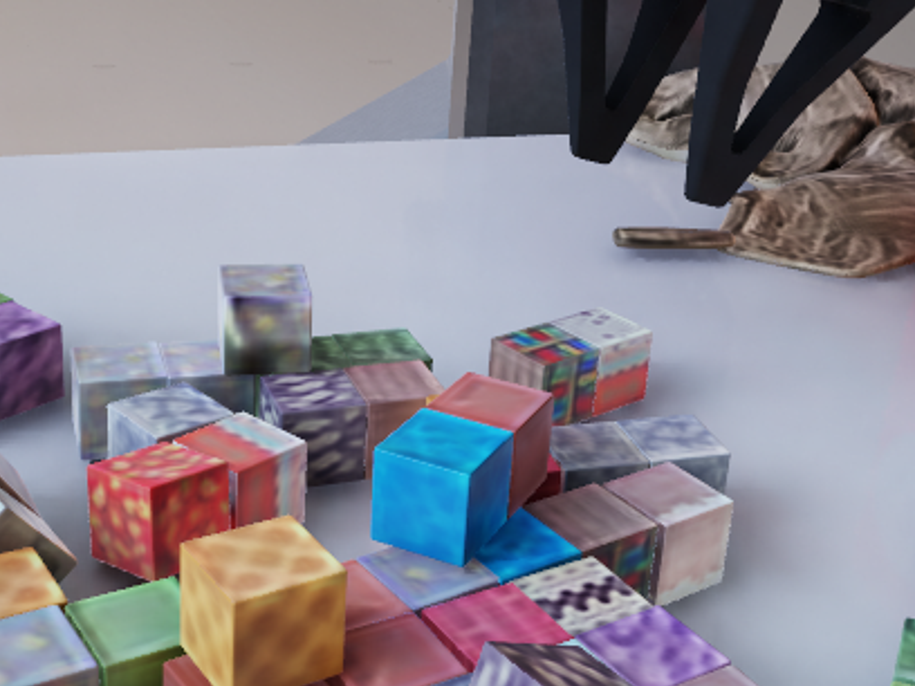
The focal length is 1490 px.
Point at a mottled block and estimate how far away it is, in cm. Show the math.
Position in the image: (263, 294)
Endpoints: (264, 265), (264, 373)
Span in pixels = 373 − 265 = 108 px
Actual span ≈ 2.7 cm
Depth = focal length × actual span ÷ span in pixels = 1490 × 2.7 ÷ 108 = 37.3 cm
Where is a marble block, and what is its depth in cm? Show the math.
Position in the image: (169, 418)
Endpoints: (107, 432), (217, 401)
Span in pixels = √((217 − 107)² + (432 − 401)²) = 114 px
Actual span ≈ 2.4 cm
Depth = focal length × actual span ÷ span in pixels = 1490 × 2.4 ÷ 114 = 31.4 cm
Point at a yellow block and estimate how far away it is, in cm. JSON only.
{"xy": [267, 599], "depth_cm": 23.2}
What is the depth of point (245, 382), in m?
0.35
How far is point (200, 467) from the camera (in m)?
0.30
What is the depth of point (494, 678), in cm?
22.1
